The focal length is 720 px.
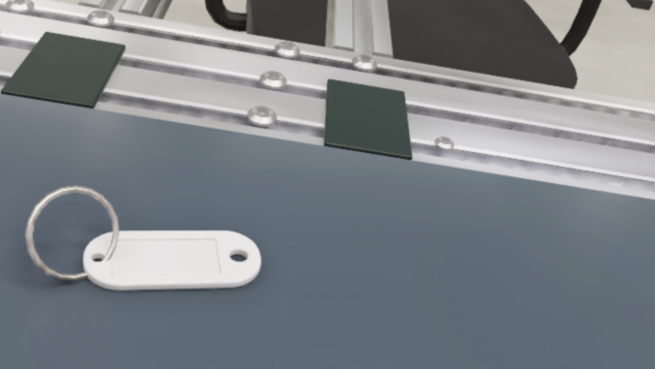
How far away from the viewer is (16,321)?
7.10 inches

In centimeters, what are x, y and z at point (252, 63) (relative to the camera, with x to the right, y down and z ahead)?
(-3.3, -5.3, 31.8)

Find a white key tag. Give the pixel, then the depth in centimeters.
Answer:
[159,252], 20.6 centimeters

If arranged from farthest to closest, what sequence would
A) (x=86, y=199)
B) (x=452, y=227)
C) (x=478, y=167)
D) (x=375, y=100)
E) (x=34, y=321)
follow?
(x=375, y=100) → (x=478, y=167) → (x=452, y=227) → (x=86, y=199) → (x=34, y=321)

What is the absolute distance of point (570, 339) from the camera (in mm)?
212

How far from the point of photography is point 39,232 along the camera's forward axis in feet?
0.679

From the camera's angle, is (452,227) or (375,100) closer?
(452,227)

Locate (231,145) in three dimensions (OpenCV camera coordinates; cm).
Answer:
(-3.5, -1.4, 26.0)

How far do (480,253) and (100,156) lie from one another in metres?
0.131

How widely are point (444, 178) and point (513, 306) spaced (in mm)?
64

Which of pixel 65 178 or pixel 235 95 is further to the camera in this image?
pixel 235 95

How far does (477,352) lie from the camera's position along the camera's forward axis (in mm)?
201

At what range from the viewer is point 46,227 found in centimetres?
20.9

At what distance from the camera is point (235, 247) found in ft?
0.698

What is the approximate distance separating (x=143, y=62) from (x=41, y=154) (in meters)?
0.083

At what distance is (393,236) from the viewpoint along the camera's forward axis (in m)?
0.235

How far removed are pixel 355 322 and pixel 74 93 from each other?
0.143 meters

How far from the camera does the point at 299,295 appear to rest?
20.6 cm
